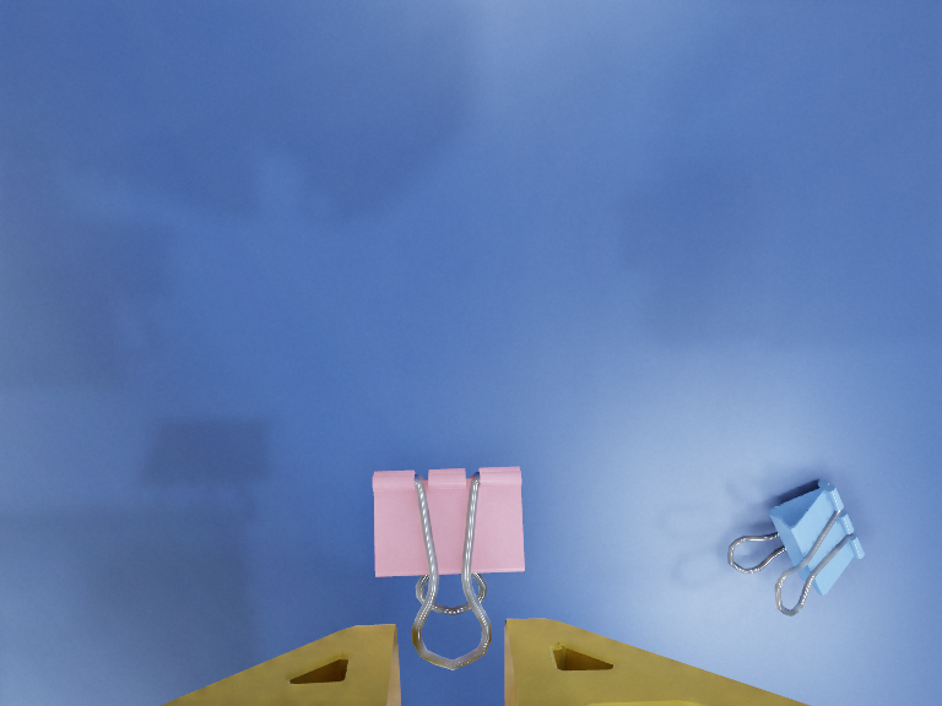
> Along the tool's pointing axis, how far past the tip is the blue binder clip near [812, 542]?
3.7cm
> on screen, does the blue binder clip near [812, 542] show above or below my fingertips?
above
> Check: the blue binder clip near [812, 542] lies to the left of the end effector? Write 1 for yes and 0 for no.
0
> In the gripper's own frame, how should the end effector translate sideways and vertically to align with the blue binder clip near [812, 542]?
right 5.3cm and down 1.7cm
